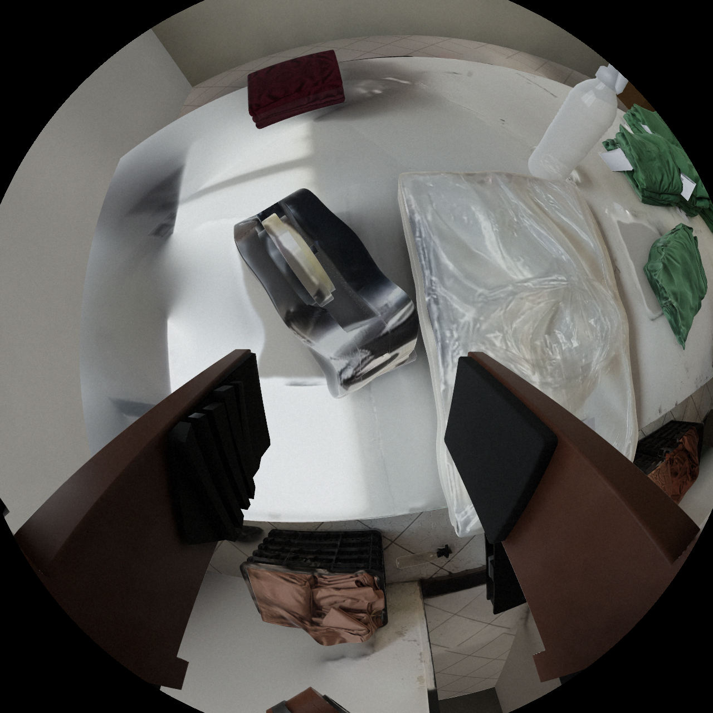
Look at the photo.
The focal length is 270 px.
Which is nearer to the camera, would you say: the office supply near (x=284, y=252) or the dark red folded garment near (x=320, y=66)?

It's the office supply.

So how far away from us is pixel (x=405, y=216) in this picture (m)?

Close to 0.230 meters.

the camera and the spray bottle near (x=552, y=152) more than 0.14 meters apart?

yes

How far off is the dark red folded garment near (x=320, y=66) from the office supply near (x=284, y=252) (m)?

Straight line: 0.406 meters.

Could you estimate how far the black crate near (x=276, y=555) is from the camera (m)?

The black crate near (x=276, y=555) sits about 0.842 meters away.

